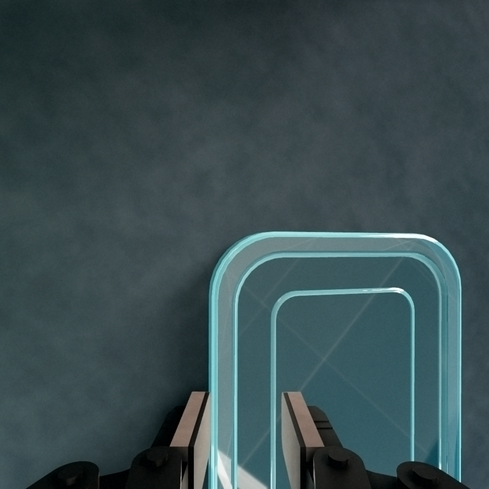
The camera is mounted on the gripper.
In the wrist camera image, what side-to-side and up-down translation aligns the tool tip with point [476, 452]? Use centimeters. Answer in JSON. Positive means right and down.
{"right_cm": 11.8, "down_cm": 4.0}
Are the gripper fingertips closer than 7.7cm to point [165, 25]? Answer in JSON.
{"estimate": false}
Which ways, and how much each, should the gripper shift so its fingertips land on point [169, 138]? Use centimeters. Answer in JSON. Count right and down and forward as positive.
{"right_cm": -3.0, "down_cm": -10.8, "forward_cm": 1.1}
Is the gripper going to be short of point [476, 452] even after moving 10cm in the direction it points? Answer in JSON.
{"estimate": false}
